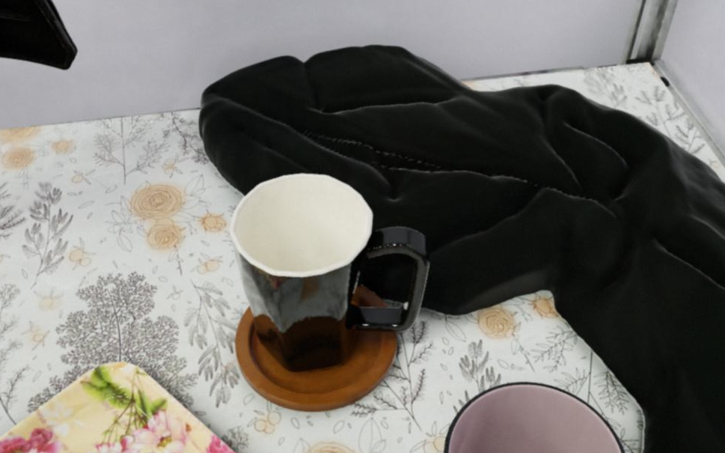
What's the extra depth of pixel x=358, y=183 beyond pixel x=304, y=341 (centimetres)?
10.0 cm

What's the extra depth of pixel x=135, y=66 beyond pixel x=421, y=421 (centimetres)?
25.3 cm

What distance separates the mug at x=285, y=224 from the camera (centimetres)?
51.8 cm

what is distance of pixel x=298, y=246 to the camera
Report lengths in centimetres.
53.2 cm

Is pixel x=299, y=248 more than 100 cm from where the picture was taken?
No

